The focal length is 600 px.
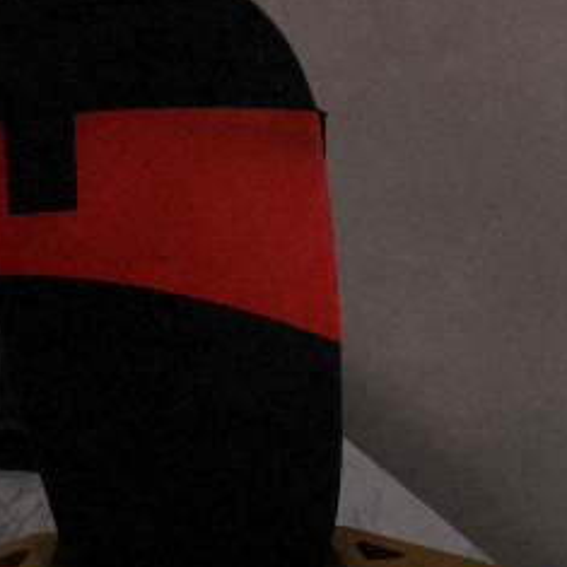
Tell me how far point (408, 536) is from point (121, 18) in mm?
516

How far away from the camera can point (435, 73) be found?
47.9cm

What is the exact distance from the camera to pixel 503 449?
0.558 m

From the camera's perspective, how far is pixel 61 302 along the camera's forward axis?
6.1cm

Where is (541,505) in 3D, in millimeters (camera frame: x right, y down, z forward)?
(279, 216, 557)

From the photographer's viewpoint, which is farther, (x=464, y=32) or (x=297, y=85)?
(x=464, y=32)

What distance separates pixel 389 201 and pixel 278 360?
0.483 metres

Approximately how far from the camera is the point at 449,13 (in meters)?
0.457

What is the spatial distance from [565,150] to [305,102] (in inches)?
18.40

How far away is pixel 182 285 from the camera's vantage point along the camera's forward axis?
0.204 ft

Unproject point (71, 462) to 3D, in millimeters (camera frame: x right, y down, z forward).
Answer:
(-25, 20, 63)

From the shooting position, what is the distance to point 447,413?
1.876 ft

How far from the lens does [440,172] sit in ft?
1.657

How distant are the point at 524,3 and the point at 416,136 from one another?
5.99 inches

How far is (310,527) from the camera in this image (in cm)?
7.0

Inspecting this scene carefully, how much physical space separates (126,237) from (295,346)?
0.022m

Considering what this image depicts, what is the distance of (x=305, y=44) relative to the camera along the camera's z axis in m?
0.511

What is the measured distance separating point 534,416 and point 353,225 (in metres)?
0.250

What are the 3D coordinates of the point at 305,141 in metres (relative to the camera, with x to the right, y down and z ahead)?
(0.003, -0.015, 0.063)

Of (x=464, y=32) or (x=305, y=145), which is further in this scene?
(x=464, y=32)
